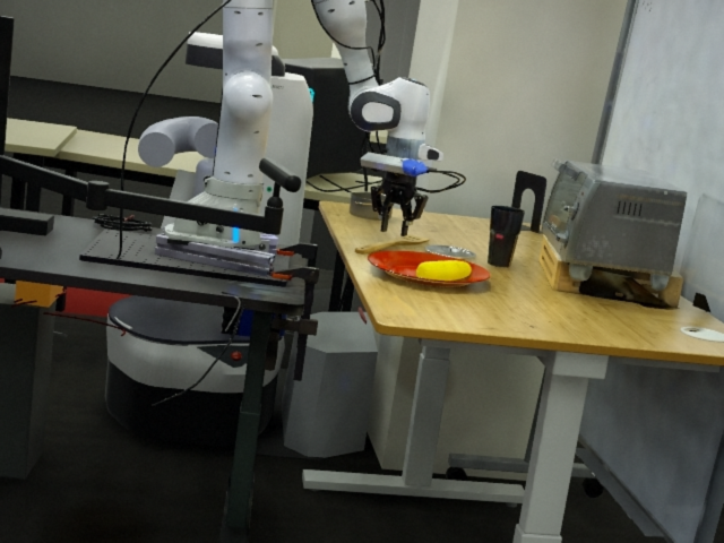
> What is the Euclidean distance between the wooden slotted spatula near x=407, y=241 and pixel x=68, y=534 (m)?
Looks like 1.11 m.
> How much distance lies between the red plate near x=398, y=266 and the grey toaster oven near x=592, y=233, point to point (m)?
About 0.41 m.
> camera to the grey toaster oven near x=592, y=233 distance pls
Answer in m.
Roughly 2.26 m.
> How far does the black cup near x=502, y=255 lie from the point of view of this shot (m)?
The black cup near x=502, y=255 sits about 2.49 m away.
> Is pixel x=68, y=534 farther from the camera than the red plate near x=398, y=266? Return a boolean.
true
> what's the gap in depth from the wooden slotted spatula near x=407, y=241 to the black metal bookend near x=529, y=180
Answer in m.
Something like 0.42 m.
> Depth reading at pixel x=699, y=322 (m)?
2.22 m.
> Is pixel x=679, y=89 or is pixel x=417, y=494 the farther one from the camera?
Probably pixel x=417, y=494.
